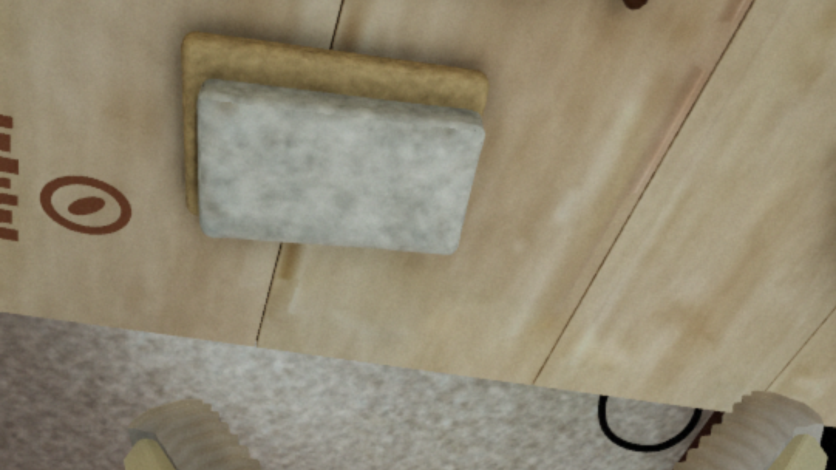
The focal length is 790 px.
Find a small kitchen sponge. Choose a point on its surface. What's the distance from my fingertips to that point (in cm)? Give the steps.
Where the fingertips would meet: pixel (477, 399), depth ≈ 18.4 cm
Small kitchen sponge: pixel (244, 118), depth ≈ 28.3 cm
Ahead = object depth - fingertip depth = 28.3 - 18.4 = 9.9 cm
Right of the fingertips ≈ -8.6 cm
Down from the fingertips ≈ -8.5 cm
Distance = √(ahead² + right² + down²) = √(9.9² + (-8.6)² + (-8.5)²) = 15.6 cm
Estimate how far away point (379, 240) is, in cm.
32.9
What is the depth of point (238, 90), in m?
0.28
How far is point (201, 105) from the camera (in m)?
0.28
